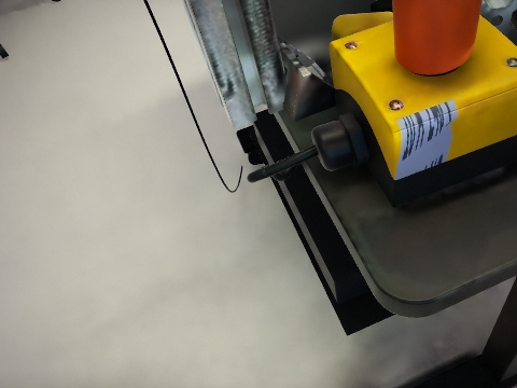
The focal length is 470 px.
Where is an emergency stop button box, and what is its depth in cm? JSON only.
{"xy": [418, 109], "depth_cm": 20.1}
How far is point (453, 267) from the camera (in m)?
0.21
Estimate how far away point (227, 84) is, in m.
0.27
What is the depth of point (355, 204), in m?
0.24
